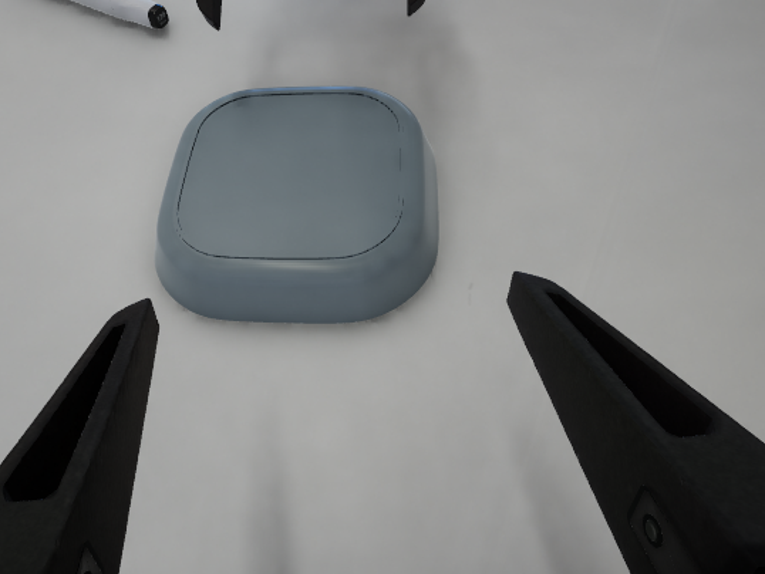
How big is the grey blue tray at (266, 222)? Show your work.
Actual span ≈ 12.1 cm
Opposite edges: (160, 204), (437, 204)
Span in pixels = 437 - 160 = 277 px
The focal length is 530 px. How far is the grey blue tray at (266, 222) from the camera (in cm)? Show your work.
Distance from the camera = focal length × actual span / span in pixels = 530 × 12.1 / 277 = 23.2 cm
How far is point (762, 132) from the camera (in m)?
0.254
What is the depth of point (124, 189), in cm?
27.4
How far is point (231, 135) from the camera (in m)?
0.251
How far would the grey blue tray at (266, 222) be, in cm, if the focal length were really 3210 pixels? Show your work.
Distance from the camera = focal length × actual span / span in pixels = 3210 × 12.1 / 277 = 140.2 cm
